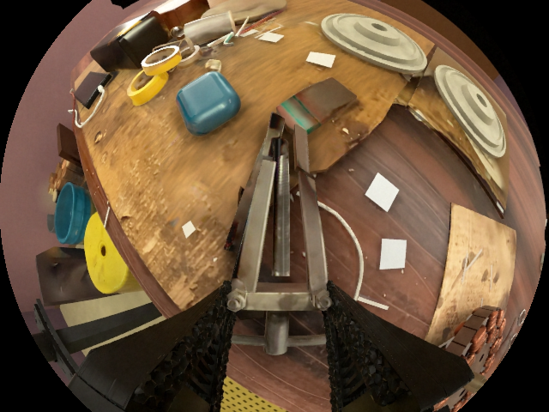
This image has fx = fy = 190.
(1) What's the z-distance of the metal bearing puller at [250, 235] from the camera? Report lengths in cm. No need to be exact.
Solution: 9
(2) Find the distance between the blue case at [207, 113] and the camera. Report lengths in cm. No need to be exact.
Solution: 11
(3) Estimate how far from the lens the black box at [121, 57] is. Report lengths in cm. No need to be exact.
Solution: 14
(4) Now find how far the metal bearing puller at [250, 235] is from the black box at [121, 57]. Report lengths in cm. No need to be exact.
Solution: 30
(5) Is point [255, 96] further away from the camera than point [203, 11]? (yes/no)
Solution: No
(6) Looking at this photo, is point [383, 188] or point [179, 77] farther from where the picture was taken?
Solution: point [179, 77]
